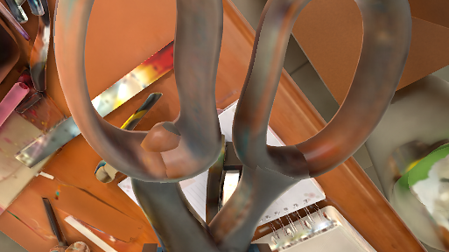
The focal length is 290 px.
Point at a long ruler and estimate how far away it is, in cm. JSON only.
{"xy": [160, 66], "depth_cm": 32.0}
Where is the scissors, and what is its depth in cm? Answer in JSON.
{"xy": [150, 156], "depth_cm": 8.9}
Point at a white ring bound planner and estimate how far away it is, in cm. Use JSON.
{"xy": [286, 206], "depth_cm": 35.8}
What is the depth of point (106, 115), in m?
0.358
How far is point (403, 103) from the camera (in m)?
0.801
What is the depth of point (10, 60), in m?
0.322
